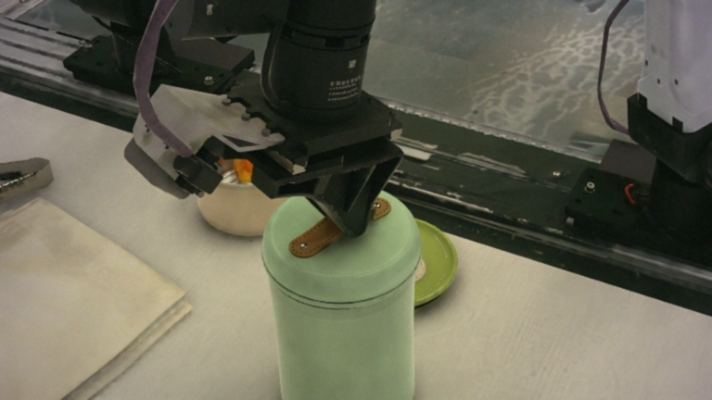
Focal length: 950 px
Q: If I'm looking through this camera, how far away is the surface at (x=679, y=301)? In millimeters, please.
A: Estimated at 839 millimeters.
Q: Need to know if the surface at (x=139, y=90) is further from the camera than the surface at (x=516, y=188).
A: Nope.
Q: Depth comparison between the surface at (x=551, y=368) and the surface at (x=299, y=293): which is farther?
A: The surface at (x=551, y=368) is more distant.
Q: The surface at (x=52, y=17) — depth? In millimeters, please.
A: About 1237 millimeters.
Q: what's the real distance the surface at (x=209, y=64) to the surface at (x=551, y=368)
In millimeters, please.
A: They're about 556 millimeters apart.
